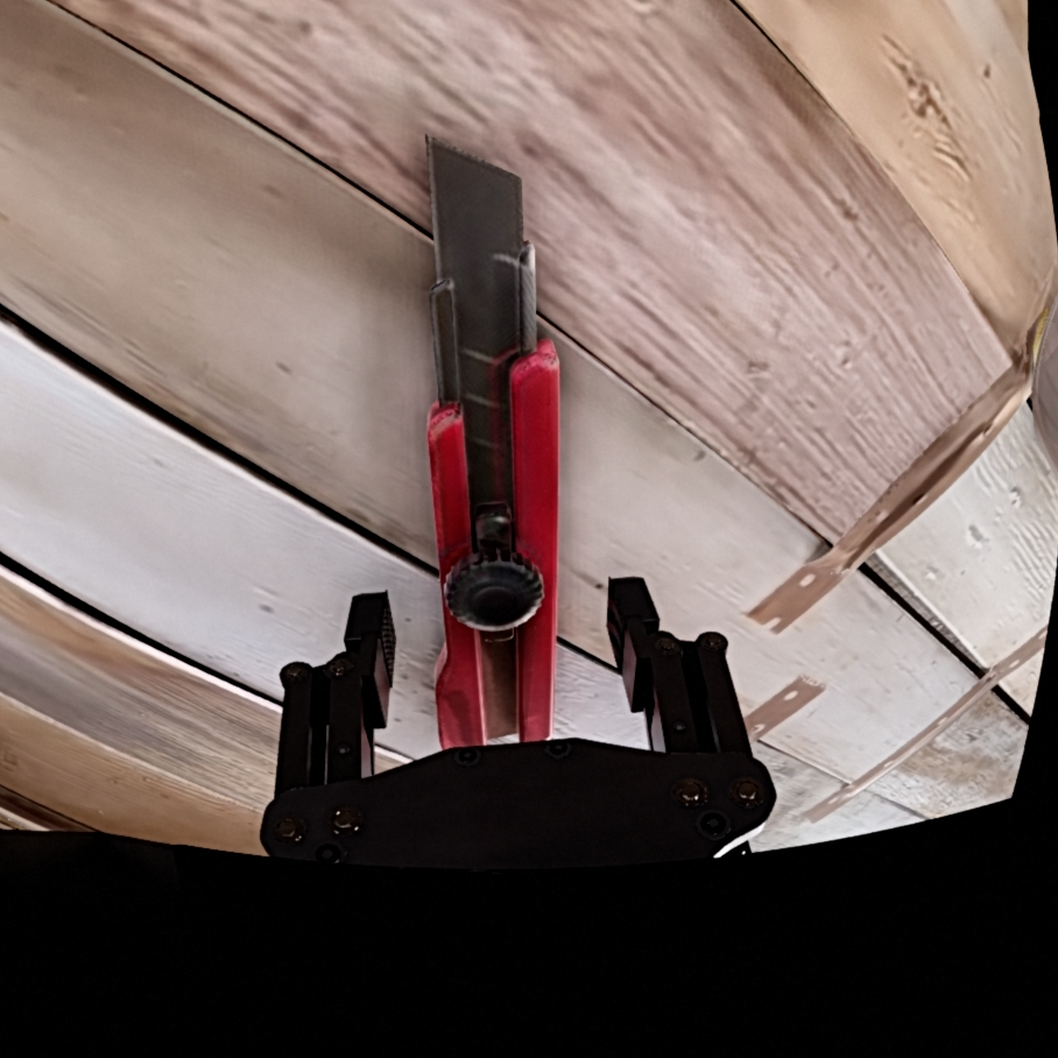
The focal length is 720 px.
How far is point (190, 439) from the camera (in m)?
0.168
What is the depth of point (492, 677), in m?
0.203
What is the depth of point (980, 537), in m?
0.188
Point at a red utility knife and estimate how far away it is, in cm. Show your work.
Pixel: (478, 439)
Endpoints: (427, 442), (559, 441)
Size in pixels = √((559 − 427)² + (442 − 441)²) = 132 px
Real size ≈ 2.8 cm
Distance = focal length × real size / size in pixels = 720 × 2.8 / 132 = 15.3 cm
